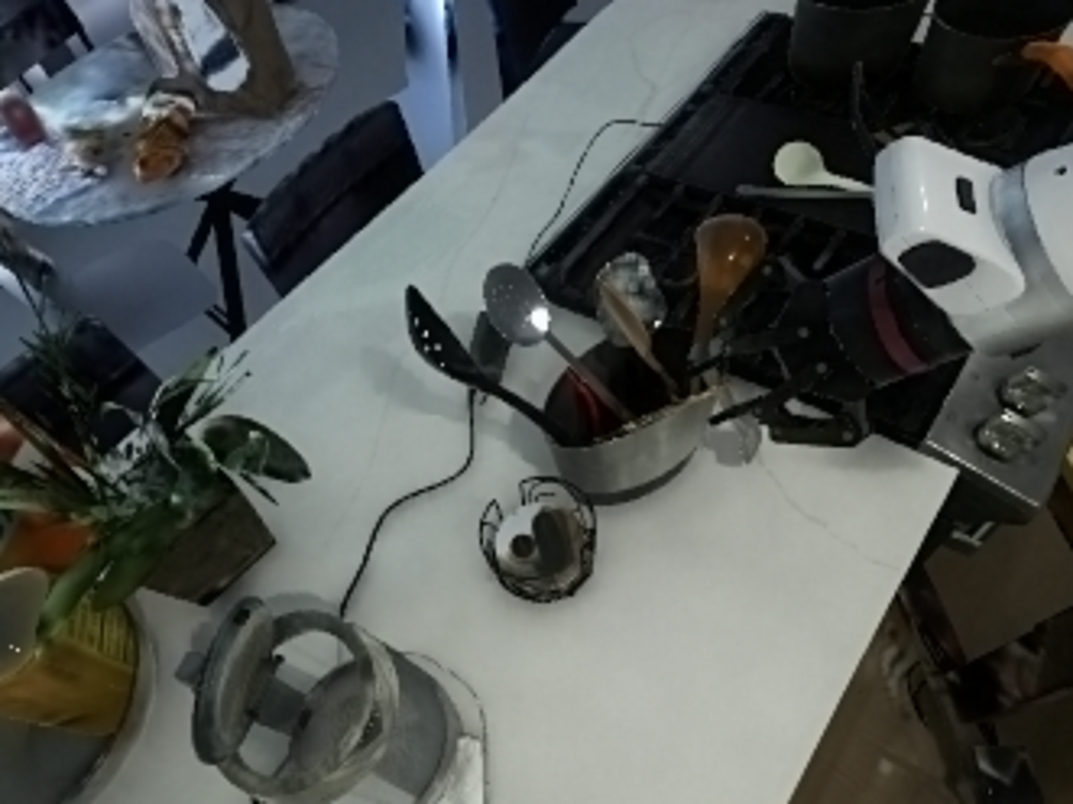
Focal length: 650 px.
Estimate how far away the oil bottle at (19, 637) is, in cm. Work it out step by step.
Actual size ≈ 14.1 cm
Edges: (2, 716), (35, 567)
Size in pixels = √((35 − 2)² + (716 − 567)²) = 153 px
Depth = focal length × actual size ÷ size in pixels = 650 × 14.1 ÷ 153 = 59.9 cm
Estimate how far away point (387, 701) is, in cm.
45.8
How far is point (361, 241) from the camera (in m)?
1.092
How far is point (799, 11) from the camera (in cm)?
98.9
